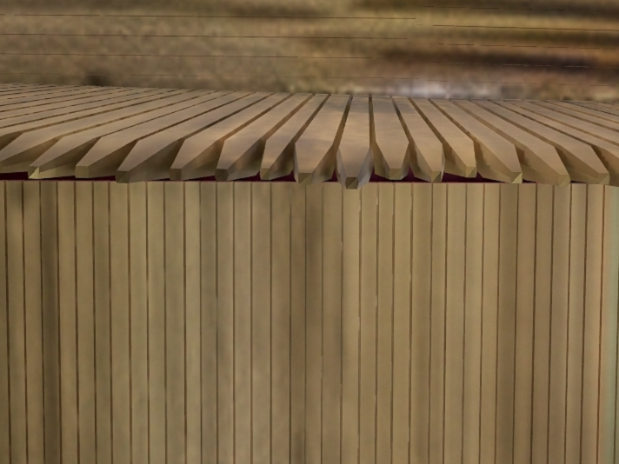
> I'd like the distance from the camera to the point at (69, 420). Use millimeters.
It's roughly 112 mm from the lens.
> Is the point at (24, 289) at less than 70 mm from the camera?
nope
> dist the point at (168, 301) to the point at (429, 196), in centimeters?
It's about 2.5 cm.
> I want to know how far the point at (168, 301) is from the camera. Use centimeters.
11.1 cm.
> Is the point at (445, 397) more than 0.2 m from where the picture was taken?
nope
